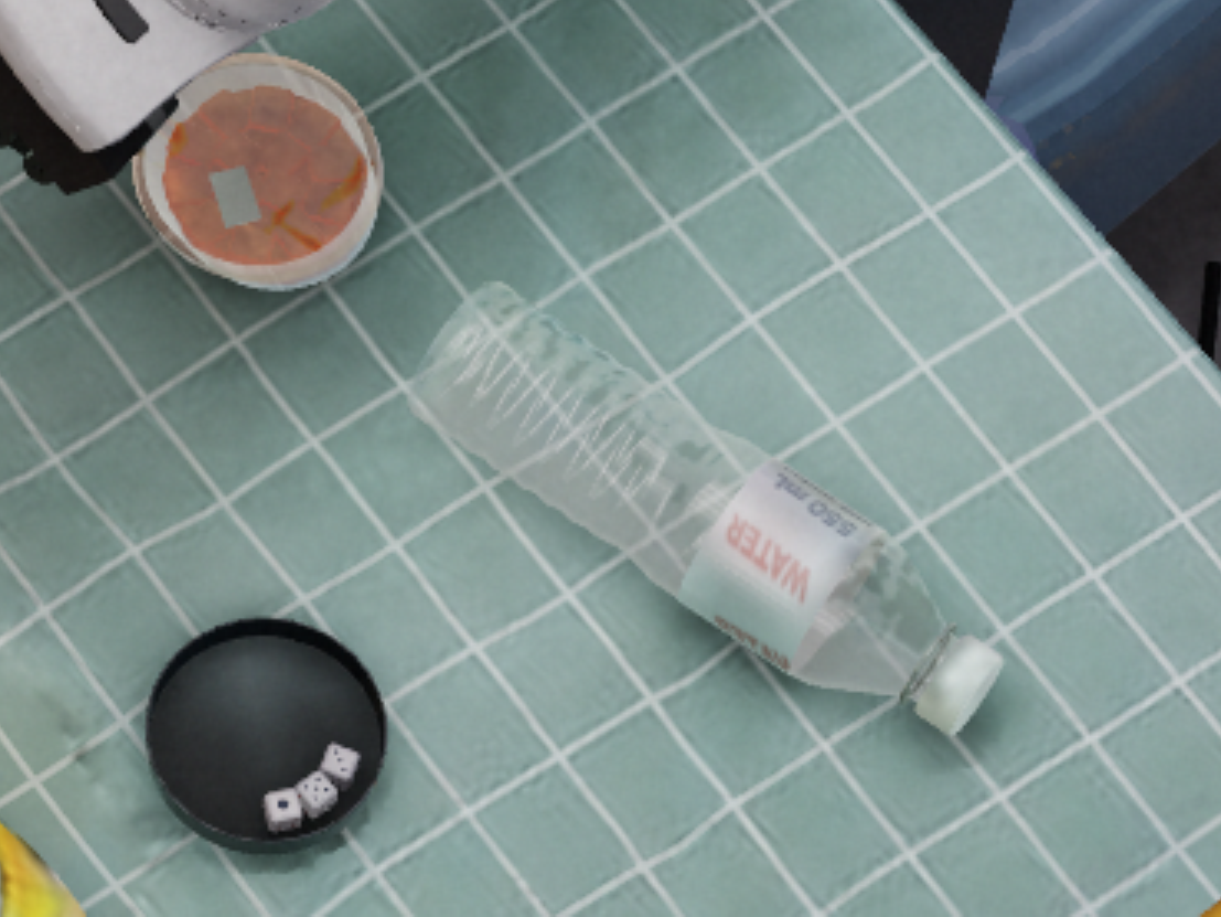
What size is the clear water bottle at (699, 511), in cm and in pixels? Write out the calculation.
Physical size ~ 20.5 cm
Edge pixels: (437, 336), (936, 669)
Apparent size = sqrt((936 - 437)**2 + (669 - 336)**2) = 600 px
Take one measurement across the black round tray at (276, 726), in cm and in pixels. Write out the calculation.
Physical size ~ 8.3 cm
Edge pixels: (146, 734), (386, 734)
Apparent size = 386 - 146 = 240 px
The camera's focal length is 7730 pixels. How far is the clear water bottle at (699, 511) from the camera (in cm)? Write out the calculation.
Depth = focal length * physical size / apparent size = 7730 * 20.5 / 600 = 264.1 cm
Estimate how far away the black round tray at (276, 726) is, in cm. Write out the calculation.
Depth = focal length * physical size / apparent size = 7730 * 8.3 / 240 = 267.3 cm
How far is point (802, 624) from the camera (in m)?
2.630
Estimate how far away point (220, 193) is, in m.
2.693
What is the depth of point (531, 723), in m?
2.666
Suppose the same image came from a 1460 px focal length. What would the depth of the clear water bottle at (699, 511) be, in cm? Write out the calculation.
Depth = focal length * physical size / apparent size = 1460 * 20.5 / 600 = 49.9 cm
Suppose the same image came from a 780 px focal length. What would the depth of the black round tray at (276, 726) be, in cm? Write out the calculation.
Depth = focal length * physical size / apparent size = 780 * 8.3 / 240 = 27.0 cm
